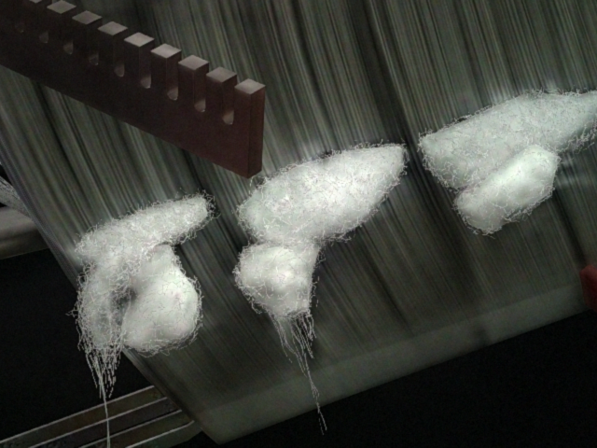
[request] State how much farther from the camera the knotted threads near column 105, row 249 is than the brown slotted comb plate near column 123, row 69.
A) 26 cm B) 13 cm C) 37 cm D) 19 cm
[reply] B
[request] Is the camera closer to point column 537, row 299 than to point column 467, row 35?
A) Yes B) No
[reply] B
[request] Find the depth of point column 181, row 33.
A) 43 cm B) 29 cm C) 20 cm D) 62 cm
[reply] D
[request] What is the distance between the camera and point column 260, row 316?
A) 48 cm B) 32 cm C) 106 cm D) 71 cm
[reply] D
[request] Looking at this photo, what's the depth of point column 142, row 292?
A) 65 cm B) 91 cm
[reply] A
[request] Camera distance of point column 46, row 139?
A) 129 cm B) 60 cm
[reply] B
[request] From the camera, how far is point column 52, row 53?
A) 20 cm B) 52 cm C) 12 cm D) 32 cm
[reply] B
